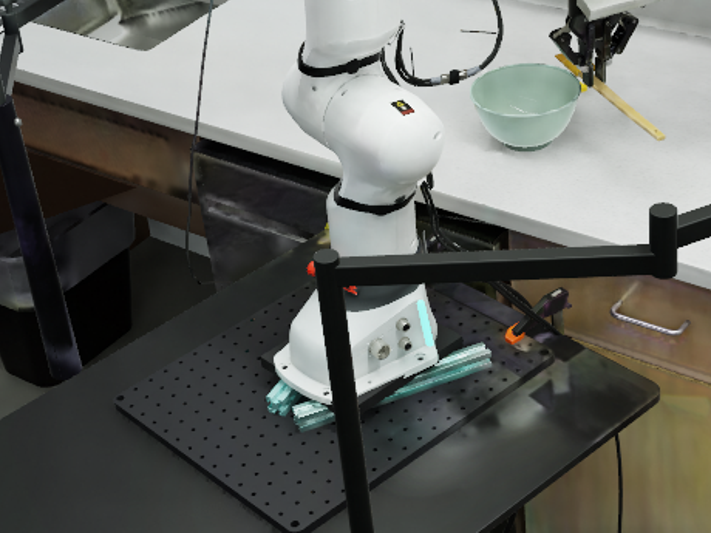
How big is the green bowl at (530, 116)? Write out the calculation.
Physical span ≈ 14.7 cm
Opposite edges: (474, 107), (574, 107)
Span in pixels = 574 - 474 = 100 px
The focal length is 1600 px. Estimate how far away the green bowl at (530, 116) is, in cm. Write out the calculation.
Depth = focal length × physical span / span in pixels = 1600 × 14.7 / 100 = 235.2 cm
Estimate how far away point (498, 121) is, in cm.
237.2
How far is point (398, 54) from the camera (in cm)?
204.1
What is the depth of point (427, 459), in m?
1.966
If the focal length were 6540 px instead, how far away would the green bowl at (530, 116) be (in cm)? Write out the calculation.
Depth = focal length × physical span / span in pixels = 6540 × 14.7 / 100 = 961.4 cm
